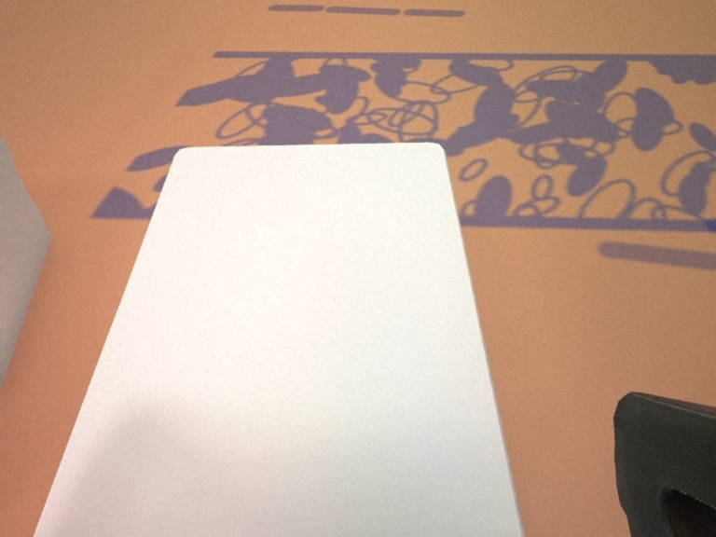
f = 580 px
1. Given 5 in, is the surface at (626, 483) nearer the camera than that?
Yes.
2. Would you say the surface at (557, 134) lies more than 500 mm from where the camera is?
No.
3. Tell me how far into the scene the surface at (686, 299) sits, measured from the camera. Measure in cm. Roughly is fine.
22 cm.
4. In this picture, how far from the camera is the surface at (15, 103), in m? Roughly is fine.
0.33 m.
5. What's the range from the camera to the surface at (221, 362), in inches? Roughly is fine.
5 in.
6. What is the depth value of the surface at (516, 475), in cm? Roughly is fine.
17 cm.
